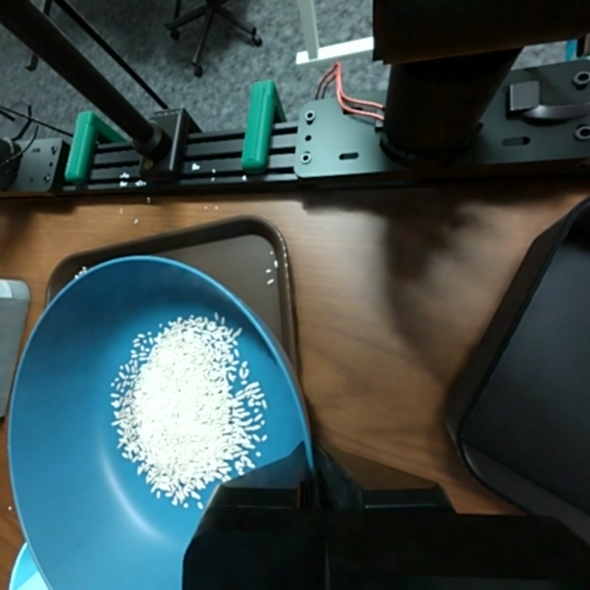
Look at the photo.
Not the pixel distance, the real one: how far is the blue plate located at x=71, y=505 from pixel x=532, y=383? About 325 mm.
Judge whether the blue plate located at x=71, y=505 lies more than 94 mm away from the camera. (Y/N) Y.
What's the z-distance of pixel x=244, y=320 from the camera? About 148 mm.
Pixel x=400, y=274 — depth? About 192 mm.
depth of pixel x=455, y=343 About 176 mm.
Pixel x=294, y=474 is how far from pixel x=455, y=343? About 168 mm.
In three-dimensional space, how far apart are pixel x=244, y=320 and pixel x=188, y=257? About 137 mm.
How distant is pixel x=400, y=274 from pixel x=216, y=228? About 176 mm.
